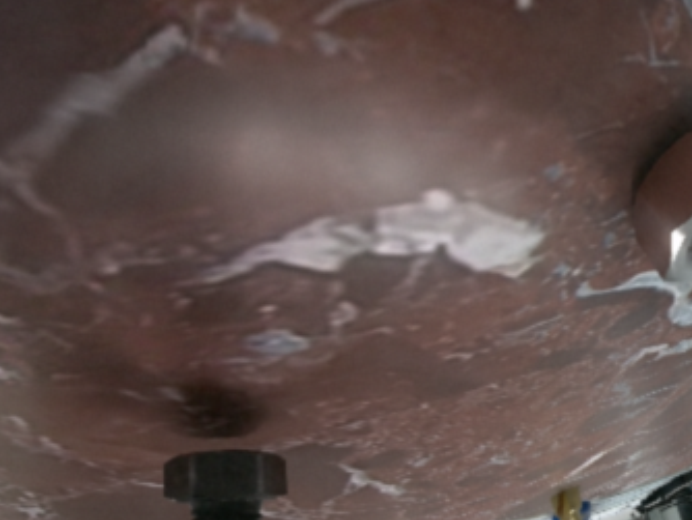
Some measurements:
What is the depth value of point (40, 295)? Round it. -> 6 cm
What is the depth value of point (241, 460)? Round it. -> 8 cm
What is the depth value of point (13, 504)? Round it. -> 13 cm
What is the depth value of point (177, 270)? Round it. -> 6 cm
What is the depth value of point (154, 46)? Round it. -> 4 cm
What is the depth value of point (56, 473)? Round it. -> 11 cm
